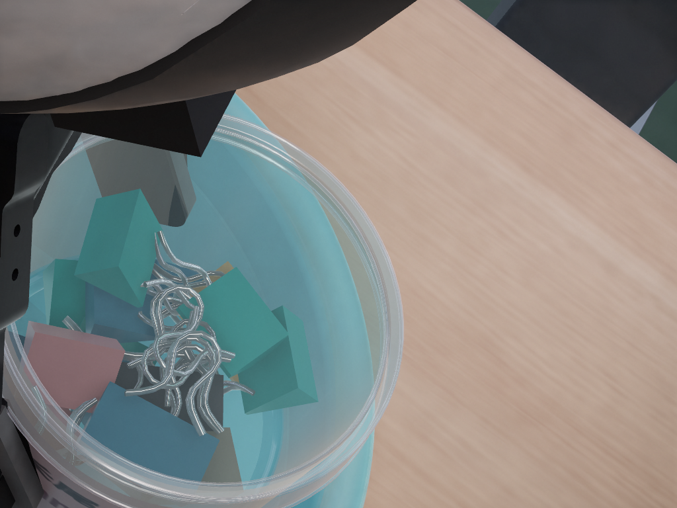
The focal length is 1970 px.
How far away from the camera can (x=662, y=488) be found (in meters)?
0.635

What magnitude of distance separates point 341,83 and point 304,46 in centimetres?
48.2

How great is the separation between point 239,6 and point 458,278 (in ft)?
1.570

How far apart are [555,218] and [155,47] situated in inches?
19.91

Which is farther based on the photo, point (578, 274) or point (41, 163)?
point (578, 274)

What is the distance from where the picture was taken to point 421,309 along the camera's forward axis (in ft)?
2.071

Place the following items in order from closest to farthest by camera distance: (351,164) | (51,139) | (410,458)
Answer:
(51,139)
(410,458)
(351,164)

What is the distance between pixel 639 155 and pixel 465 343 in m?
0.110

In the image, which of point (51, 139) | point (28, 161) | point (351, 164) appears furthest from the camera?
point (351, 164)

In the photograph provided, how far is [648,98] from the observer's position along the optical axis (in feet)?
2.976

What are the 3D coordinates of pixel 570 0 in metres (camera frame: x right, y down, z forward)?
(0.104, -0.114, 0.885)

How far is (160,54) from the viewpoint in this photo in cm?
17.1

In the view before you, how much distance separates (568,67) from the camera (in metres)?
0.917

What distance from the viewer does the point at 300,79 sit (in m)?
0.654

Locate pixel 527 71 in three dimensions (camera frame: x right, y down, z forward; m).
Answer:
(0.066, -0.064, 0.692)

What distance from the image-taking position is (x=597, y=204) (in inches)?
26.65

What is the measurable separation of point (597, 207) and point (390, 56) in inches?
3.46

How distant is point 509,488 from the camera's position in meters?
0.614

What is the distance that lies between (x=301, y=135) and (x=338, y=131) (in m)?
0.013

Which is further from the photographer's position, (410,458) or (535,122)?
(535,122)

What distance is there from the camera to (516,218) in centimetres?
66.1

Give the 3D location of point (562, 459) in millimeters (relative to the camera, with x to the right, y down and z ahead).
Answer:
(71, 65, 626)

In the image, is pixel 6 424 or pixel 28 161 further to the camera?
pixel 6 424
